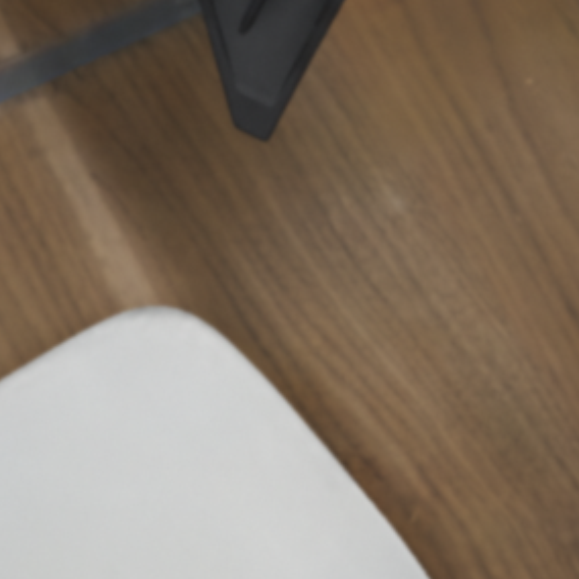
Operator: Tell me how far into the scene the spot at pixel [121, 357] sits, measured from the camera.
Robot: About 1.29 m
Operator: Calculate the distance from the spot at pixel [353, 298] to the spot at pixel [194, 158].
Robot: About 0.09 m
Operator: Please compute the straight-line distance between the spot at pixel [506, 296] and the spot at pixel [396, 575].
Robot: About 0.13 m
Operator: What's the 3D distance the spot at pixel [370, 221] to the spot at pixel [121, 357]?
Robot: About 0.11 m
Operator: The spot at pixel [396, 575] — depth?
Robot: About 1.22 m
